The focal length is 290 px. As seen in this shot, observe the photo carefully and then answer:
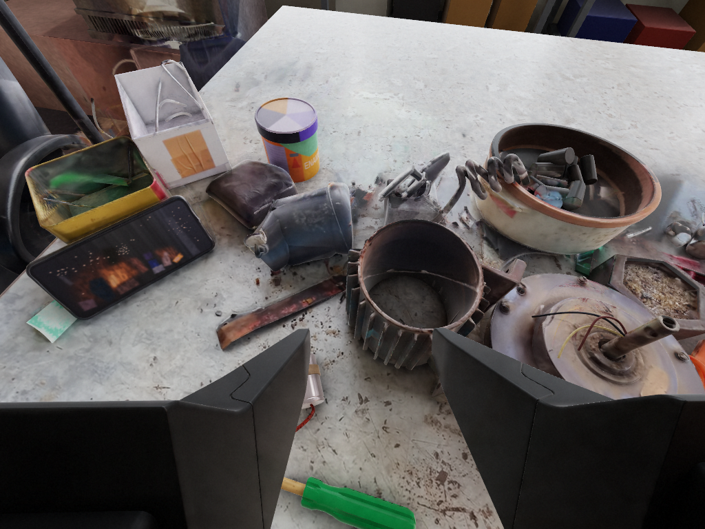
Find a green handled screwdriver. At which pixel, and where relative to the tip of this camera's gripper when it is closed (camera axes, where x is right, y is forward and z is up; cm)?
[351, 508], offset (-0.8, 13.6, -17.5)

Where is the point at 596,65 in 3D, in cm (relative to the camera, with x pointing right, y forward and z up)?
(62.4, 74.8, 50.8)

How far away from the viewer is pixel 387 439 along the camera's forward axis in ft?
0.96

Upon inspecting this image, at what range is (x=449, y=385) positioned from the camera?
0.09 metres

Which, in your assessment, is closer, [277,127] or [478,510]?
[478,510]

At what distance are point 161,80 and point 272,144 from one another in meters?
0.22

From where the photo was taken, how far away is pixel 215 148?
16.06 inches

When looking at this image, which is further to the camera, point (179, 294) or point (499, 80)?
point (499, 80)

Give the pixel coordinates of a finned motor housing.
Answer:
(463, 285)

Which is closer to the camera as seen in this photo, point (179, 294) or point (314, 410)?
point (314, 410)

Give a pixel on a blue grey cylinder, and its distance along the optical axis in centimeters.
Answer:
(310, 226), 36.2 centimeters

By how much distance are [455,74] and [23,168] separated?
3.300 feet

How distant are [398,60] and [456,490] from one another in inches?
34.00

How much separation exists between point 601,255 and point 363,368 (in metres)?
0.38

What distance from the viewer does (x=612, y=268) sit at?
0.36 meters

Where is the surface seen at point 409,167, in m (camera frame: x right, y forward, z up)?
(0.071, 0.362, 0.120)

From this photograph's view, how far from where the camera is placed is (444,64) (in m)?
0.73

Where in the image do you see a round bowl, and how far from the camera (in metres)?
[574,204], 0.388 metres

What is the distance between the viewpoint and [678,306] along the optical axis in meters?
0.34

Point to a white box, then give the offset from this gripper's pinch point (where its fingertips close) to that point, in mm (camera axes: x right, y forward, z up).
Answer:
(155, 93), offset (-322, 361, 303)

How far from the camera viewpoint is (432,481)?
275 millimetres

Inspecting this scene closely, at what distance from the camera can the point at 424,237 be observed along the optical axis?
32.5 cm
